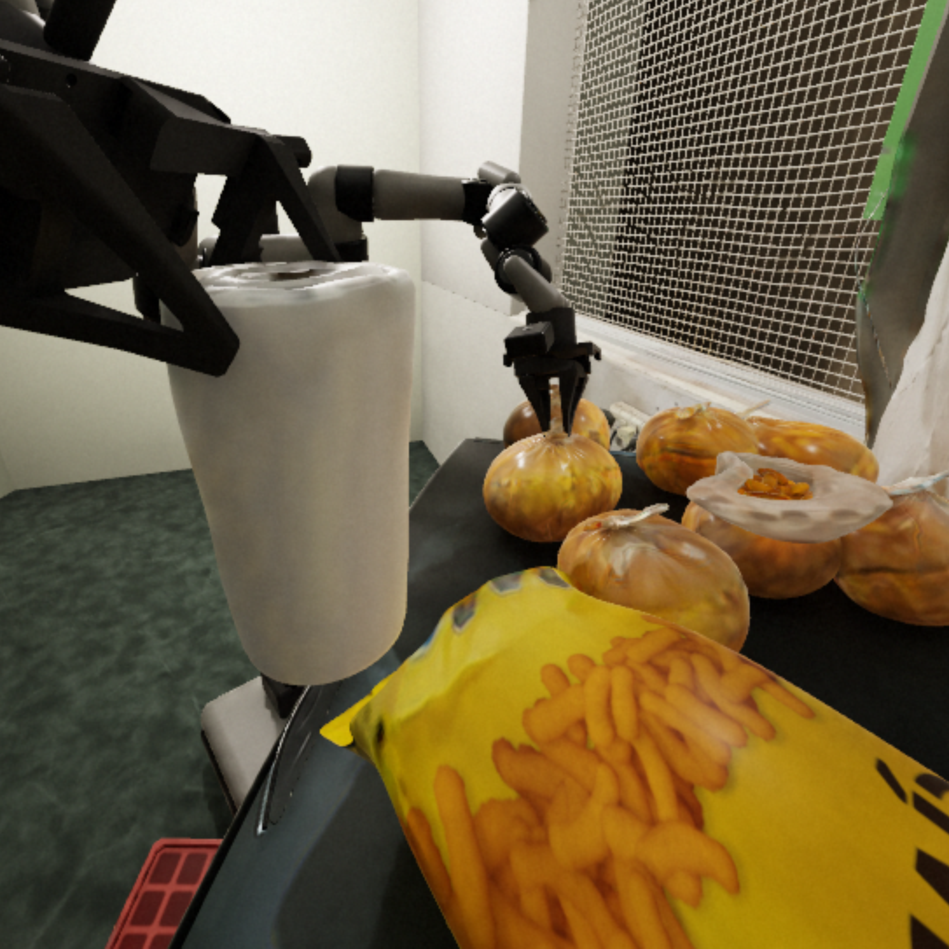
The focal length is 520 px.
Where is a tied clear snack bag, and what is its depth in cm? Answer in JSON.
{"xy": [558, 493], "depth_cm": 55.1}
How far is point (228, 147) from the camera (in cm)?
21.0
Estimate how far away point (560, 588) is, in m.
0.36
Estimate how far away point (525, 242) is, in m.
0.61
